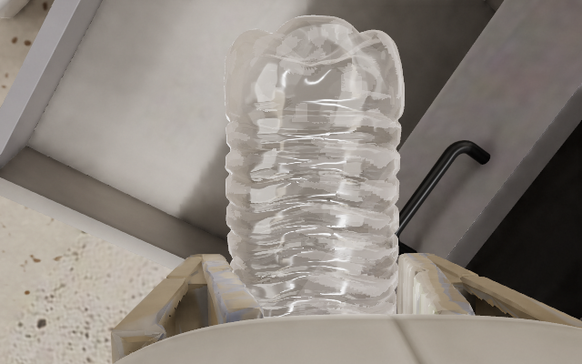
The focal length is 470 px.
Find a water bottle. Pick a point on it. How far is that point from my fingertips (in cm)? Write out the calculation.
Where the fingertips would meet: pixel (309, 279), depth ~ 17.1 cm
Water bottle: pixel (287, 162), depth ~ 13.7 cm
Ahead = object depth - fingertip depth = 13.7 - 17.1 = -3.4 cm
Right of the fingertips ~ -0.8 cm
Down from the fingertips ~ -4.2 cm
Distance = sqrt(ahead**2 + right**2 + down**2) = sqrt((-3.4)**2 + (-0.8)**2 + (-4.2)**2) = 5.5 cm
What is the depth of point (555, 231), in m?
0.48
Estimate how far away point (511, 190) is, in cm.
30.2
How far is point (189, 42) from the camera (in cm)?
56.9
